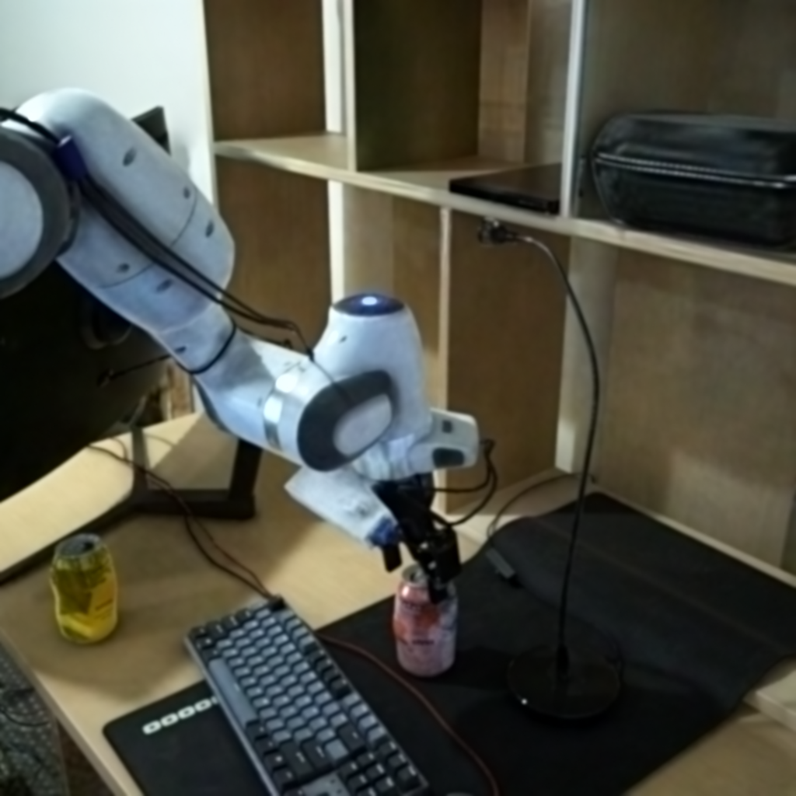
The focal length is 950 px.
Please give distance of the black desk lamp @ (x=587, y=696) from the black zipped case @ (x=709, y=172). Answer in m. 0.559 meters.
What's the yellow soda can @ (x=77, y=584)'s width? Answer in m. 0.070 meters.
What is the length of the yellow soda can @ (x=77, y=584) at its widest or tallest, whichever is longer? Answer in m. 0.128 meters.
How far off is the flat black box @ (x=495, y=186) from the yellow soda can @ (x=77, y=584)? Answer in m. 0.688 meters.
